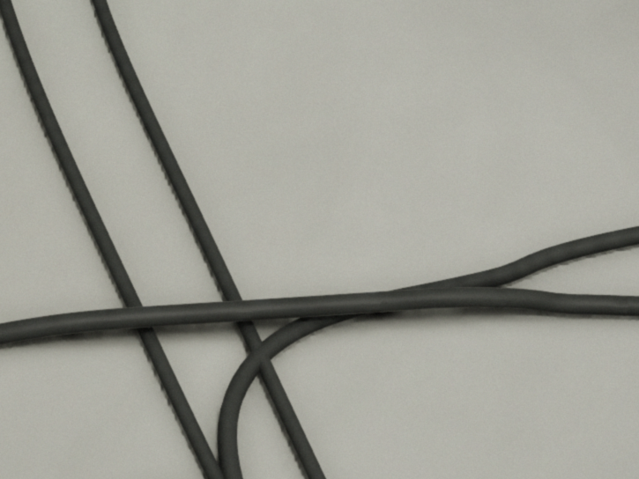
Operator: Guess how far the spot at pixel x=136, y=474 is from the lens. Use cm. Number only.
Robot: 83.5
Operator: Say the depth of the spot at pixel x=278, y=445. Use cm. Number only.
Robot: 84.7
Operator: What's the z-distance of the spot at pixel x=211, y=375 from the camera (cm)? Number only.
Robot: 86.1
Operator: Please report the distance between the lens and the spot at pixel x=636, y=156. Use cm. Number only.
Robot: 94.0
